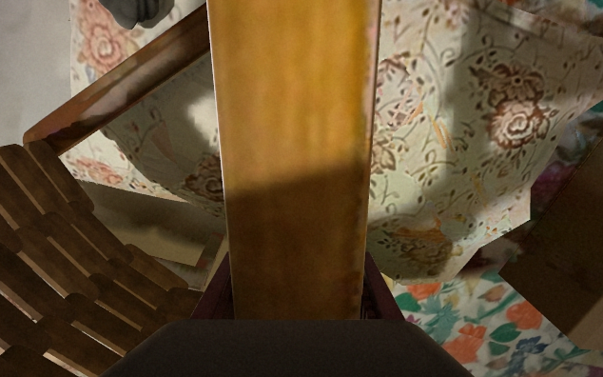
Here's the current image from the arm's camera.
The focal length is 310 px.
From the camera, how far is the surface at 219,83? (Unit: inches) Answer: 2.7 in
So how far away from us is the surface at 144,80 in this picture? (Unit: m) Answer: 0.312 m
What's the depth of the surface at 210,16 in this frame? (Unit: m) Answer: 0.064 m
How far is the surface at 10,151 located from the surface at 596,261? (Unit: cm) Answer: 86.1 cm
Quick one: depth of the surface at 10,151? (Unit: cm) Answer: 29.0 cm
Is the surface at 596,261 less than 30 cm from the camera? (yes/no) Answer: no
